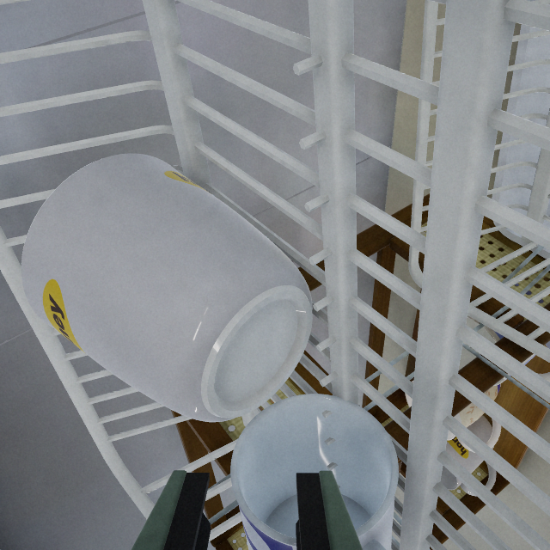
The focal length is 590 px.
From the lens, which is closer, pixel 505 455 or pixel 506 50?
pixel 506 50

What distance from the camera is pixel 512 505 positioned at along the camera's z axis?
84.6 centimetres

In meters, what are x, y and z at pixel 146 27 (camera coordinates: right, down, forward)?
(-0.096, -0.184, 0.438)

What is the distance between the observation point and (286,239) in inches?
26.88

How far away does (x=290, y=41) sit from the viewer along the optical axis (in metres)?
0.162

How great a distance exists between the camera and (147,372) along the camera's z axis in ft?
0.650

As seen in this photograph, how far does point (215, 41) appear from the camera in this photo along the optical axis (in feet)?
1.573

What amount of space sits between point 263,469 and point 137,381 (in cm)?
8.4

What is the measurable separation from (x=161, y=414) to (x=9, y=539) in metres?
0.220

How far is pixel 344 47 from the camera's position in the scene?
5.76 inches

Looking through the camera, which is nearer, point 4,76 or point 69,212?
point 69,212

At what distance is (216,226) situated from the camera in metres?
0.208

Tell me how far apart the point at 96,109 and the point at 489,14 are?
0.396 meters

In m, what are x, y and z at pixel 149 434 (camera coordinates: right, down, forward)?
(-0.157, 0.200, 0.739)

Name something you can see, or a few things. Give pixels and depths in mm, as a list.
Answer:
- white mug (111, 270): 202 mm

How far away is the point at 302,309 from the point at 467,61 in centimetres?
12.0

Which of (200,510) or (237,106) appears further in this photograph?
(237,106)

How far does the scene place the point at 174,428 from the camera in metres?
0.766
